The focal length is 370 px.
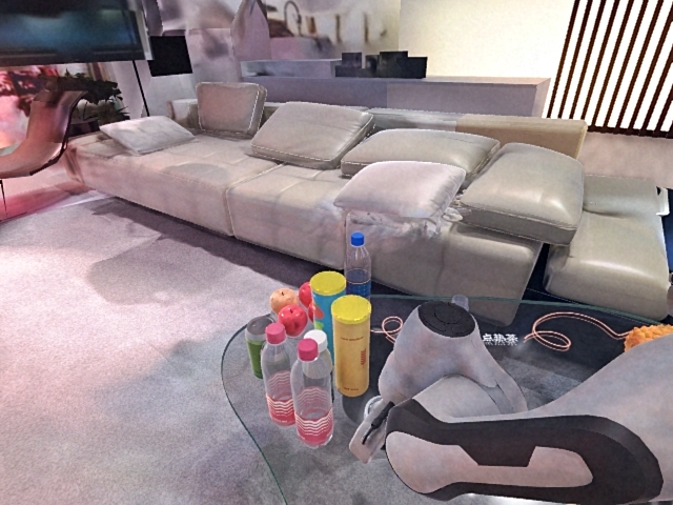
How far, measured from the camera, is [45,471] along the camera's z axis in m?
1.00

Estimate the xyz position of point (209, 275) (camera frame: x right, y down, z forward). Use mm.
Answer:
(-623, 111, 1808)

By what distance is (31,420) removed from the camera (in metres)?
1.14

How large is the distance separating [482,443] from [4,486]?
4.212ft

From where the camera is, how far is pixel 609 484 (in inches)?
9.68

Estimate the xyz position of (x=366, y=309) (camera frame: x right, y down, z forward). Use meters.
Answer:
(0.053, 0.101, 0.647)

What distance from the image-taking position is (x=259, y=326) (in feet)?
2.40

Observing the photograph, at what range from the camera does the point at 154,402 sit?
118.2 centimetres

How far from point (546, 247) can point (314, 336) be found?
1095 mm

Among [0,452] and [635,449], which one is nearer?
[635,449]

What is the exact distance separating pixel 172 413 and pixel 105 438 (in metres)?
0.19

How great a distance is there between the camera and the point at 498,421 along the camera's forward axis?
310mm

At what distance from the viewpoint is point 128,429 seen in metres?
1.10

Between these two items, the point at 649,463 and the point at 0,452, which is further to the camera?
the point at 0,452

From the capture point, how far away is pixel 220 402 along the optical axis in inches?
46.17

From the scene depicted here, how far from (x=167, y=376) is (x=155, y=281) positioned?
65.2 centimetres

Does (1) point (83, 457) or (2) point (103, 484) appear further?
(1) point (83, 457)
